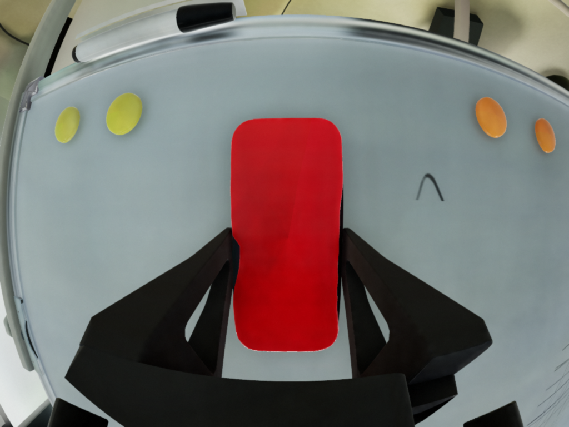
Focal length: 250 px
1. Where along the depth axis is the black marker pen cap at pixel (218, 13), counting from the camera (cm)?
10.9 cm
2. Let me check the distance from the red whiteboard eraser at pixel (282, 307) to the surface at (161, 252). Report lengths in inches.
3.0 in
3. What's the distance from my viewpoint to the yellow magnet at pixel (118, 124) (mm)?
124 mm
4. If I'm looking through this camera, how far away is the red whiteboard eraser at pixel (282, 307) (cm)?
10.6 cm
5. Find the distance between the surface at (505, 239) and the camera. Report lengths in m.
0.123 m
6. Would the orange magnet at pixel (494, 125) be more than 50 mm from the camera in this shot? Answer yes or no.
yes
